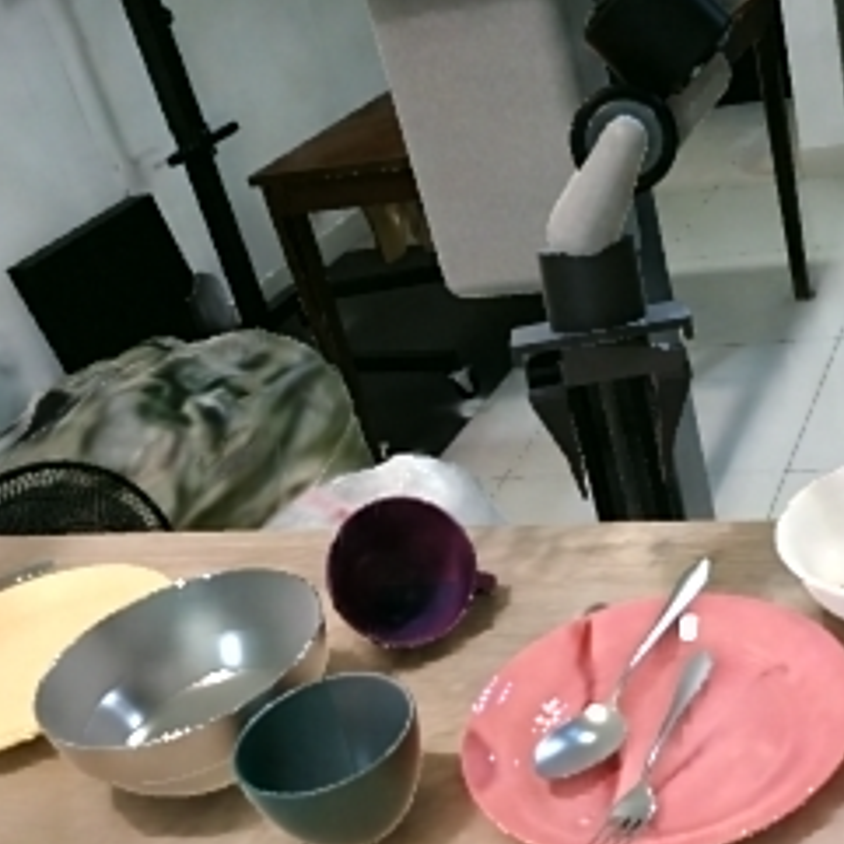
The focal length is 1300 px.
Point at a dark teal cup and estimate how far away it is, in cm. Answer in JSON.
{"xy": [351, 740], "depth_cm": 74.2}
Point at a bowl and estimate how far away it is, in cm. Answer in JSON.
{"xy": [180, 698], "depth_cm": 84.5}
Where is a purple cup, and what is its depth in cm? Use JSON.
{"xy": [425, 565], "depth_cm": 90.2}
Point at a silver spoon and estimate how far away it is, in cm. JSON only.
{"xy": [579, 744], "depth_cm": 73.3}
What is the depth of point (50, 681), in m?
0.786
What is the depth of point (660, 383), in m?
0.725
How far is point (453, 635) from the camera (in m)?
0.868
